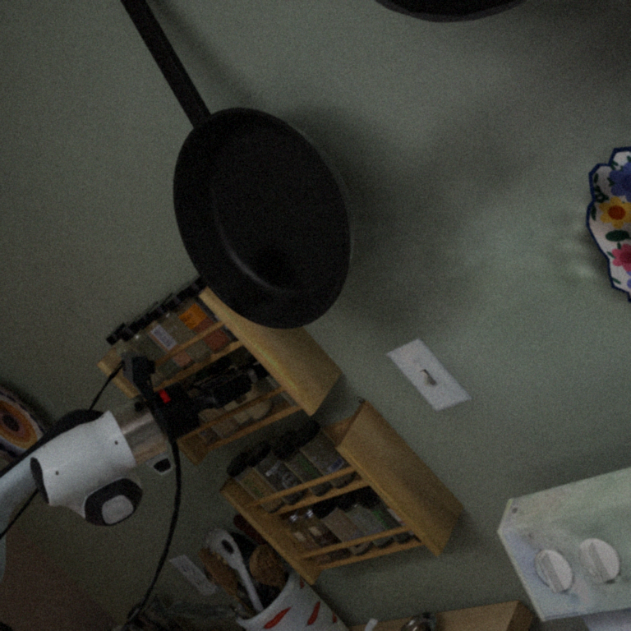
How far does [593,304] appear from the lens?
1165 mm

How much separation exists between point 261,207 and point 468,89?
0.293 m

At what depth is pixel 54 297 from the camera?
66.26 inches

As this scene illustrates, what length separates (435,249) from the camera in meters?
1.228

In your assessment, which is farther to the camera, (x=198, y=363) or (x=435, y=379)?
(x=198, y=363)

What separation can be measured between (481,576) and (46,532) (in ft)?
3.743

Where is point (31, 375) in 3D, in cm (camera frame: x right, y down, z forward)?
(-54.1, 11.4, 188.3)

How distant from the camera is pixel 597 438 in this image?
50.99 inches

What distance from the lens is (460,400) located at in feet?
4.487

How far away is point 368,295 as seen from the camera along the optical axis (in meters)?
1.331

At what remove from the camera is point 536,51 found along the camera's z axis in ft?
3.299

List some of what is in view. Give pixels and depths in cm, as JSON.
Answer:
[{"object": "frying pan", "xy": [291, 259], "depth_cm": 120.9}, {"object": "utensil", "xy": [215, 609], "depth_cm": 182.6}, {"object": "wooden spice shelf", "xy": [428, 519], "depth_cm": 145.5}, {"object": "wooden spoon", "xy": [265, 564], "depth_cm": 173.9}]

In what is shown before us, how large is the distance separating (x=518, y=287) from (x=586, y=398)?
7.19 inches

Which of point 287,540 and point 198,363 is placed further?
point 287,540

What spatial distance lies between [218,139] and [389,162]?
208 mm

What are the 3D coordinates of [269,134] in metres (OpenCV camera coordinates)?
(-0.055, -0.213, 1.159)

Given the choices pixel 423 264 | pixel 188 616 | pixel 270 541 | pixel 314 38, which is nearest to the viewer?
pixel 314 38

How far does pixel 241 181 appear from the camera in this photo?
1.214m
